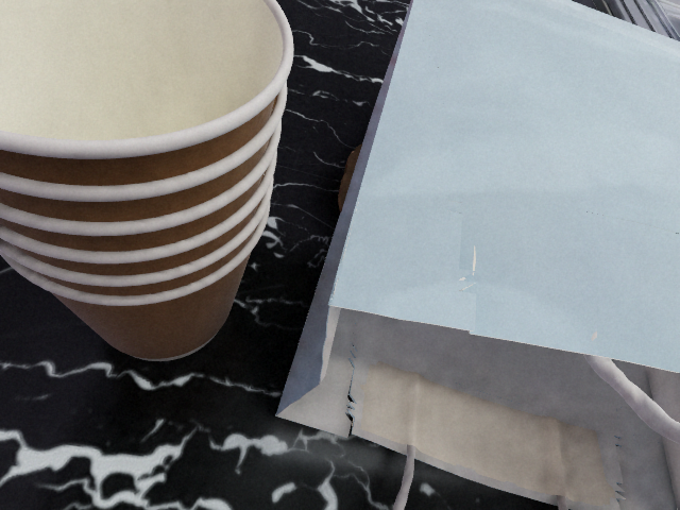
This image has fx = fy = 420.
Question: the depth at the paper cup at (118, 196)? Use cm.
Answer: around 8.4 cm

Question: How far apart, point to point, are the spot at (271, 155) and the paper cup at (118, 196)? Use cm.
Answer: around 4.4 cm

Question: is the spot at (624, 83) further away than 38 cm from cam
Answer yes or no.
Answer: no

Question: From where the camera sits, does the spot at (249, 222) lie nearer than the spot at (669, 112)? Answer yes or no.
Answer: yes

Question: Where along the depth axis is the spot at (90, 499), counting from the camera? Use cm.
Answer: around 16.9 cm

Question: The spot at (624, 83) to the spot at (9, 410), how far? Use cm.
Answer: around 30.1 cm

Question: what depth is the spot at (9, 410) at
Use cm.
Answer: around 17.8 cm

